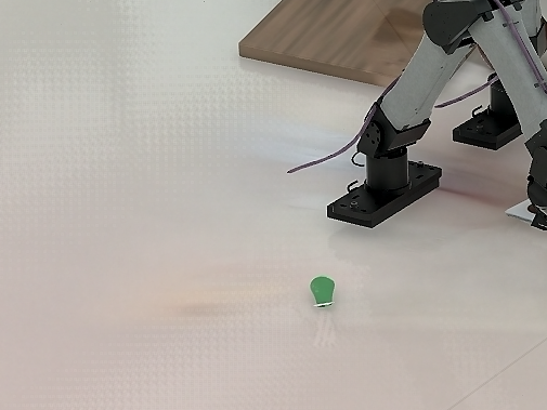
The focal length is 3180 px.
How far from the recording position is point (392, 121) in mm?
4608

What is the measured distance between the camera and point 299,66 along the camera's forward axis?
17.352ft

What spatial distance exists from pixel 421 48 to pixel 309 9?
99.2cm

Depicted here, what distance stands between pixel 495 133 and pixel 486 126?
1.34 inches

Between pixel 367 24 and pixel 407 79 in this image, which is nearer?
pixel 407 79

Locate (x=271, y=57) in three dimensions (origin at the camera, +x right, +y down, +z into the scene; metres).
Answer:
(-0.004, -0.246, 5.318)

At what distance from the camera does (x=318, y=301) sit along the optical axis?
443.8 centimetres

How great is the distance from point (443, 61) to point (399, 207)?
0.972ft

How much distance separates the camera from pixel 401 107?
4.589 metres

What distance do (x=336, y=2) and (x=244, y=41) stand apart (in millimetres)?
235

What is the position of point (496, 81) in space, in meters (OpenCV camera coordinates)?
(0.344, -0.190, 4.905)

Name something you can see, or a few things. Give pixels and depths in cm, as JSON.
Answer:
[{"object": "green handled scraper", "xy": [324, 291], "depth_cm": 444.7}, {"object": "brown board", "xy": [347, 27], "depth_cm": 539.6}]

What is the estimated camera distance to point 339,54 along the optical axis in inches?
207.86

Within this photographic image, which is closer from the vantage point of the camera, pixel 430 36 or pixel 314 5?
pixel 430 36

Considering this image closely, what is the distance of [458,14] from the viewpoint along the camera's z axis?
14.400ft

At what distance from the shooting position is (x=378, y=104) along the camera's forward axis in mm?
4624

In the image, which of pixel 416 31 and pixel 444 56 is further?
pixel 416 31

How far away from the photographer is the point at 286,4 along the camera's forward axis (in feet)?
18.088
